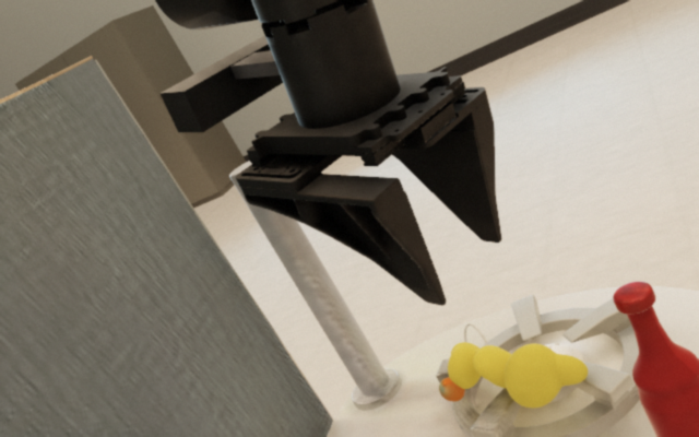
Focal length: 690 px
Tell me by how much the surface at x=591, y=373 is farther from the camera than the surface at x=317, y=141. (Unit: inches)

2.3

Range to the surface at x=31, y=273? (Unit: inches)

13.9

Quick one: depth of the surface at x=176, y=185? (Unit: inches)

18.5

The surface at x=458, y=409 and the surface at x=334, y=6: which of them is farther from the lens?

surface at x=458, y=409

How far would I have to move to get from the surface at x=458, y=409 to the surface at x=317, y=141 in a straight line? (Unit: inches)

8.6

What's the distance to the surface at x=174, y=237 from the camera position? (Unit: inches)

17.8

